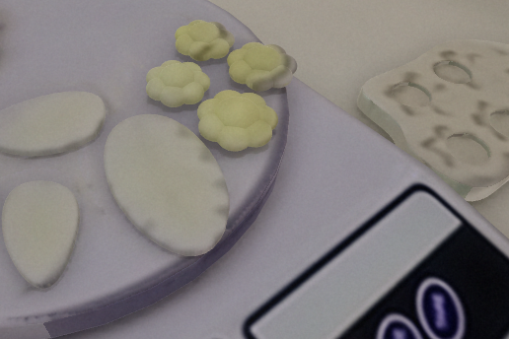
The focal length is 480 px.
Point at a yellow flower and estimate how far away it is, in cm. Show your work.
Pixel: (249, 127)
Endpoints: (198, 115), (276, 126)
Apparent span = √((276 − 198)² + (126 − 115)²) = 79 px
True span ≈ 2.1 cm
Distance = focal length × true span / apparent span = 480 × 2.1 / 79 = 12.8 cm
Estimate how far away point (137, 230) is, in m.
0.110
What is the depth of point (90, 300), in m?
0.098
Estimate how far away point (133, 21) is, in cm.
16.4
